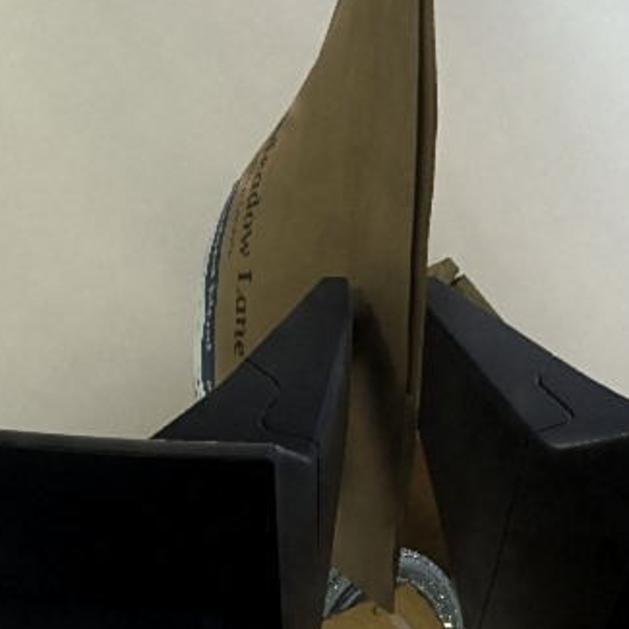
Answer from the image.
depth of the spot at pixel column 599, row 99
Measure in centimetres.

70.3

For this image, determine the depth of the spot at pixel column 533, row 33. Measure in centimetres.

67.7

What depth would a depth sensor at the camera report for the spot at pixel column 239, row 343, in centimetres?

16.9

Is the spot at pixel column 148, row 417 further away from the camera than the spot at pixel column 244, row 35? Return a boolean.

false

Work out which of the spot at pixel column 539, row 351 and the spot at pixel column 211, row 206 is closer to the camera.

spot at pixel column 539, row 351

